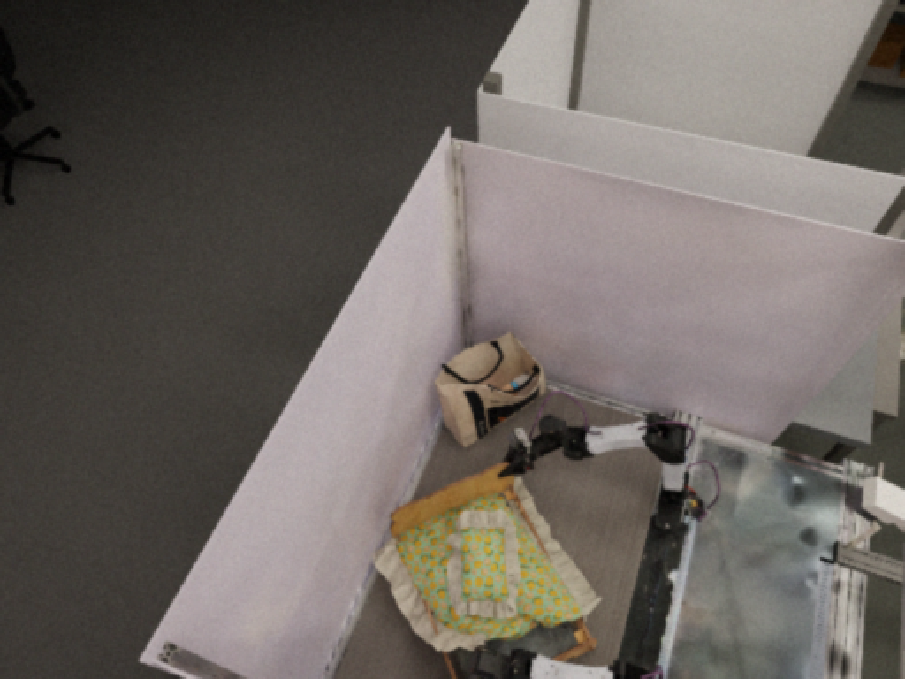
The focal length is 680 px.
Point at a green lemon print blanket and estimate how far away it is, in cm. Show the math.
Location: (547, 596)
Endpoints: (408, 620), (560, 544)
Size in pixels = sqrt((560 - 408)**2 + (620 - 544)**2) = 170 px
Real size ~ 47.3 cm
Distance from the camera = focal length * real size / size in pixels = 680 * 47.3 / 170 = 189.2 cm
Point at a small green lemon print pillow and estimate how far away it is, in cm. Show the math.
Location: (485, 575)
Endpoints: (484, 511), (484, 617)
Size in pixels = 617 - 511 = 106 px
Real size ~ 27.0 cm
Distance from the camera = focal length * real size / size in pixels = 680 * 27.0 / 106 = 173.2 cm
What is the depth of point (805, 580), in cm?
193.3
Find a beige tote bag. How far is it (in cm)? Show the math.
Location: (501, 379)
Endpoints: (442, 415), (529, 353)
Size in pixels = sqrt((529 - 442)**2 + (415 - 353)**2) = 107 px
Real size ~ 34.8 cm
Distance from the camera = focal length * real size / size in pixels = 680 * 34.8 / 107 = 221.2 cm
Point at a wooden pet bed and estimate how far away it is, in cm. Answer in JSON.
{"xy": [405, 513], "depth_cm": 187.3}
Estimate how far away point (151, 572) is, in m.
2.80
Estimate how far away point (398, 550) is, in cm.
193.9
